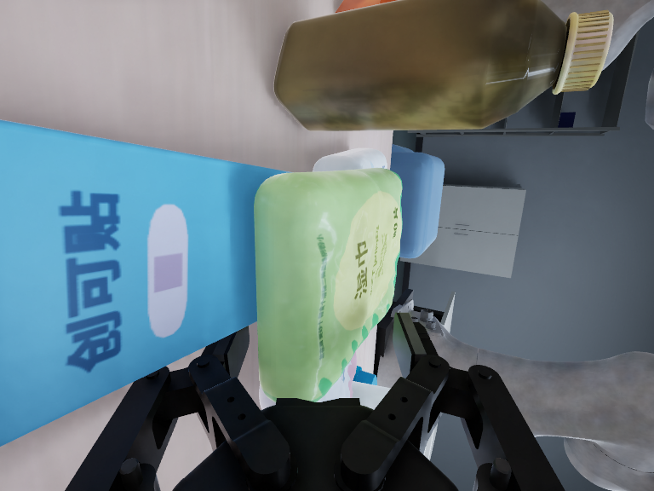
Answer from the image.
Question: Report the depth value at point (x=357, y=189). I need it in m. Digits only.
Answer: 0.161

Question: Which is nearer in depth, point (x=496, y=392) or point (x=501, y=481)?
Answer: point (x=501, y=481)

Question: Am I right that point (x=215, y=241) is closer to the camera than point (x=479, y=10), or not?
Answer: yep

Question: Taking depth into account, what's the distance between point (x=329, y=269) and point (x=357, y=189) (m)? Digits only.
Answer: 0.046

